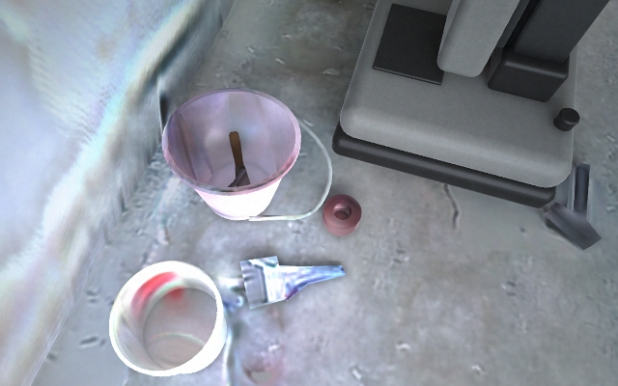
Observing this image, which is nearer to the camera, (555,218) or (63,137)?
(63,137)

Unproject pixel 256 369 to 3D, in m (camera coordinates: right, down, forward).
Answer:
(-0.103, 0.346, 0.900)

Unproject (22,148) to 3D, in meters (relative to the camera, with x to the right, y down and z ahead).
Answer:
(-0.431, -0.068, 0.689)

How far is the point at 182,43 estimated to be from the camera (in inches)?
42.99

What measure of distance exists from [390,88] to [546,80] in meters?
0.297

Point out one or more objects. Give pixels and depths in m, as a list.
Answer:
- wide brush (275, 285): 0.948 m
- white bucket (145, 314): 0.882 m
- dark grey t-shaped bracket (574, 217): 1.022 m
- large pink bucket (268, 141): 1.024 m
- putty knife (238, 163): 1.024 m
- red roll (334, 212): 1.043 m

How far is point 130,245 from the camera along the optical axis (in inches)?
39.51

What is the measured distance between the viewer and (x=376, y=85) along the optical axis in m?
0.953

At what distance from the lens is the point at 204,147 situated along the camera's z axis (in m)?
1.017

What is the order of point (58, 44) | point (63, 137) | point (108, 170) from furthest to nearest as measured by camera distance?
1. point (108, 170)
2. point (63, 137)
3. point (58, 44)

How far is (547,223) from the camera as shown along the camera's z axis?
1.049 m

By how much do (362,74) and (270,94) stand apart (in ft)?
1.004

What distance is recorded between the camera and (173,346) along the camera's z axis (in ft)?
2.847

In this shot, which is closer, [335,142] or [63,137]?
[63,137]

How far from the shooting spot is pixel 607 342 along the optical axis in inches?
36.91

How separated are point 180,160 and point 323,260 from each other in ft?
1.211

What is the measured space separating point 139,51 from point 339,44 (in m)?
0.563

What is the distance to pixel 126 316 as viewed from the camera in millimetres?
809
